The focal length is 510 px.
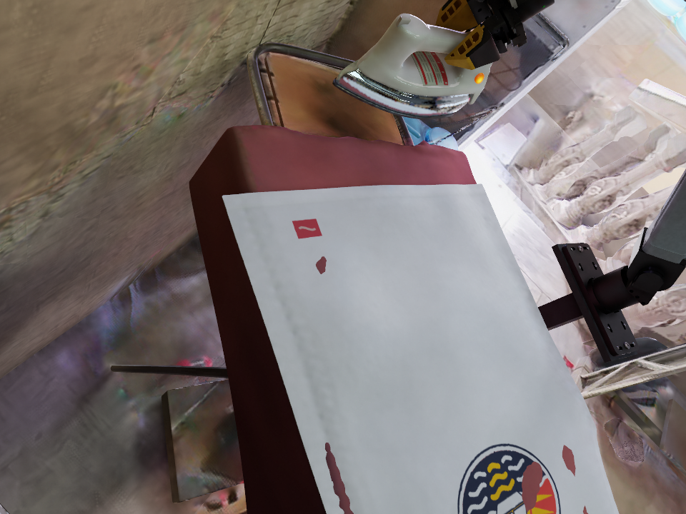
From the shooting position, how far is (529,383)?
75.5 cm

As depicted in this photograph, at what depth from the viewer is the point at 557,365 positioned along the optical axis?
81.2 centimetres

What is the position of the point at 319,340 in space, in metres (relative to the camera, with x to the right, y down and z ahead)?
(-0.027, 0.095, 0.578)

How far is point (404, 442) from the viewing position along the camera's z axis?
59.0cm

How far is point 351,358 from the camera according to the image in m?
0.59

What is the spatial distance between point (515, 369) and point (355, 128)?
436mm

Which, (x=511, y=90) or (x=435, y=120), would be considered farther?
(x=435, y=120)

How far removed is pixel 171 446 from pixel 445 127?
4.556ft

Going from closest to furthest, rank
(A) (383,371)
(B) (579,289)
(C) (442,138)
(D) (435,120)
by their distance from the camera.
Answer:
(A) (383,371), (B) (579,289), (C) (442,138), (D) (435,120)

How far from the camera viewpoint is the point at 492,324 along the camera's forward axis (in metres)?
0.76

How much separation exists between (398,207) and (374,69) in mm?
192

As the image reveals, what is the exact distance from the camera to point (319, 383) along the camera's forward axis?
0.56m

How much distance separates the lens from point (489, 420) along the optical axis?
0.68m

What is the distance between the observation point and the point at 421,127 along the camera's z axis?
5.430ft

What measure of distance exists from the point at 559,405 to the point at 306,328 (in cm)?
42.0

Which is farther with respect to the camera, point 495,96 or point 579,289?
point 495,96

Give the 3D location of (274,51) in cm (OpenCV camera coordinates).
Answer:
(-10.8, -32.6, 80.4)
